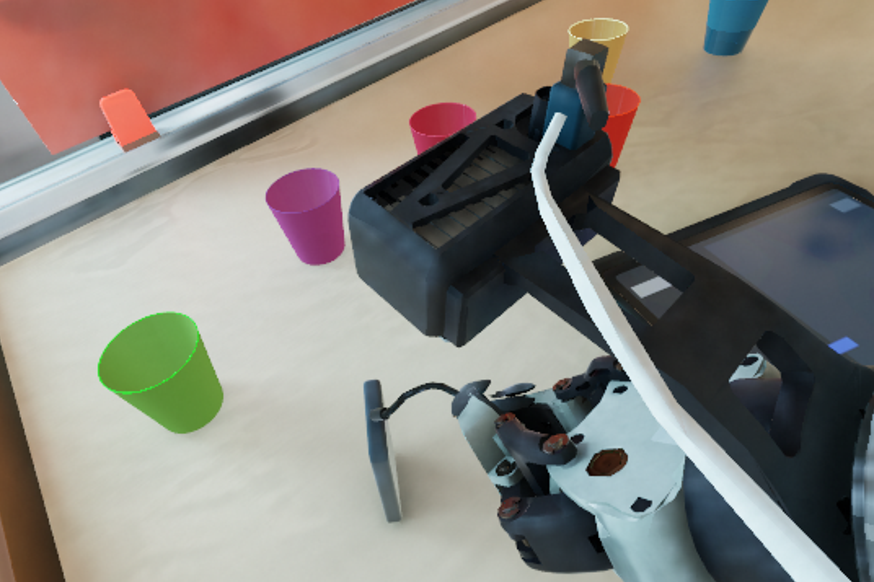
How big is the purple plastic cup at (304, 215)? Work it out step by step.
True size ≈ 10.6 cm
Endpoints: (300, 169), (309, 265)
Size in the image = sqrt((309 - 300)^2 + (265 - 169)^2) = 96 px
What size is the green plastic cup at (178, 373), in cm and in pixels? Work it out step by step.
True size ≈ 10.3 cm
Endpoints: (118, 332), (221, 402)
Size in the image = sqrt((221 - 118)^2 + (402 - 332)^2) = 125 px
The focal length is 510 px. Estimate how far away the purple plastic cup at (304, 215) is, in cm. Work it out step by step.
Depth = focal length * true size / size in the image = 510 * 10.6 / 96 = 56.3 cm
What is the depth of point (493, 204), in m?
0.12
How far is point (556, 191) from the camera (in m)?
0.12
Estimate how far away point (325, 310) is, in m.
0.52
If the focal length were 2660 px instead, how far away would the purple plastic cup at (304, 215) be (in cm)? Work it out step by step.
Depth = focal length * true size / size in the image = 2660 * 10.6 / 96 = 293.7 cm
